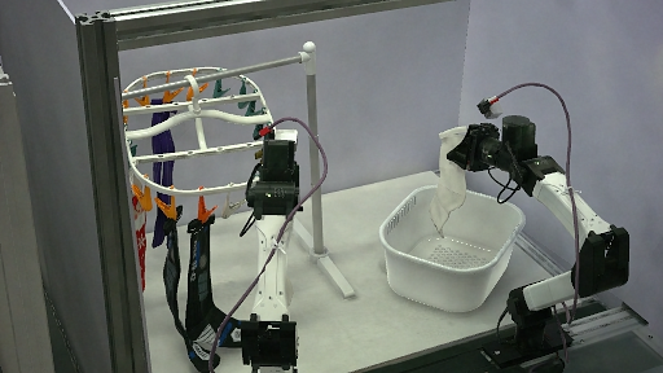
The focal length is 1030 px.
Would you say the black sock seen at 198,355 is behind the hanger stand seen at 314,244, depth-wise, from the camera's view? (Y/N) -> N
Would you say the white sock seen at 455,192 is behind the spot at pixel 97,314, depth-wise, from the camera's view? (Y/N) -> Y
Would you say the white clip hanger seen at 194,112 is behind the spot at pixel 359,108, depth-wise, from the camera's view? (Y/N) -> N
Would you say the spot at pixel 640,172 is behind the spot at pixel 110,273, depth-wise, from the camera's view? (Y/N) -> Y
Estimate the distance between the camera and the spot at pixel 381,369. Tell me briefly. -> It's roughly 7.3 ft from the lens.
how far away is the spot at pixel 387,293 from the camera in this shot
Tell me briefly. -> The depth is 8.0 ft.
